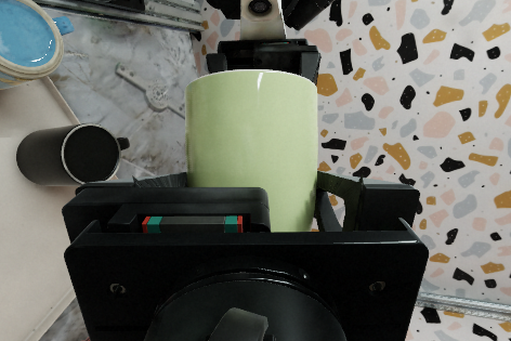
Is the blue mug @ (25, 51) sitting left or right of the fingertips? left
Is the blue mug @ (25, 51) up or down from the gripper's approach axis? up
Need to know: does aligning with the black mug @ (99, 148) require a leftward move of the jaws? yes
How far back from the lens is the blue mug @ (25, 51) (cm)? 28.5 centimeters
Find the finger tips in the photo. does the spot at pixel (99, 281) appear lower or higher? lower
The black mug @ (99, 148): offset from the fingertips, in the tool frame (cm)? 20.2 centimeters left / 4.4 centimeters down / 18.6 centimeters forward
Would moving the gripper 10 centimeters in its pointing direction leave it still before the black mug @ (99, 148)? yes
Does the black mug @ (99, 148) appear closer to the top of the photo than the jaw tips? yes
